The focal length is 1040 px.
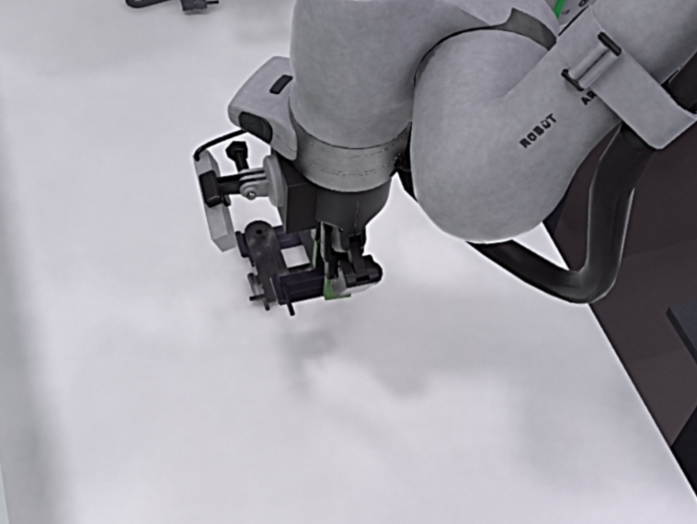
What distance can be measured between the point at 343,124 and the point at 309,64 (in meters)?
0.052

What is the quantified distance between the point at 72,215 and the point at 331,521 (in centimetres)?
42.4

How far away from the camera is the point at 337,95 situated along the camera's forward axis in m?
0.666

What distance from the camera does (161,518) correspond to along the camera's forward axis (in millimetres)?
877

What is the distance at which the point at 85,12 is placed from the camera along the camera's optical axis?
1.264 metres

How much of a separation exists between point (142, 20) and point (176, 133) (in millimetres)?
196

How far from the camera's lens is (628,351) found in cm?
187.6

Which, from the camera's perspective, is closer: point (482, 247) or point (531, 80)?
point (531, 80)

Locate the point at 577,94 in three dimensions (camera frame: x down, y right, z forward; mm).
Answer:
(-90, 124, 559)

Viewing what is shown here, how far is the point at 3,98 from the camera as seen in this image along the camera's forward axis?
116.8cm

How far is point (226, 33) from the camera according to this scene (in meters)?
1.255

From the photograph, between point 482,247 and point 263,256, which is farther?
point 263,256

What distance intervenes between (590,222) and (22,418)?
0.555 metres

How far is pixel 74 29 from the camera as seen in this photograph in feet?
4.079

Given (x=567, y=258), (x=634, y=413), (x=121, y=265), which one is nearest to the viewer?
(x=634, y=413)

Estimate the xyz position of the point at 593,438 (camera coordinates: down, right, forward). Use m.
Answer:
(0.161, 0.224, 0.945)

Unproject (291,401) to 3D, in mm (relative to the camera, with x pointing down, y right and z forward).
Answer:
(128, -52, 952)

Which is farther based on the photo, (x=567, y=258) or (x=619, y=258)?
(x=567, y=258)

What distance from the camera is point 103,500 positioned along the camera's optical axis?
88.4 cm

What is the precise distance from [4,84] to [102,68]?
110mm

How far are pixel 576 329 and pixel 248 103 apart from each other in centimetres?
43.6

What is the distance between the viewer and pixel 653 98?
54.2 centimetres

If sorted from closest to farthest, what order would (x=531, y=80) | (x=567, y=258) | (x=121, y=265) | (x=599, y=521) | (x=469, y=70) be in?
(x=531, y=80), (x=469, y=70), (x=599, y=521), (x=121, y=265), (x=567, y=258)
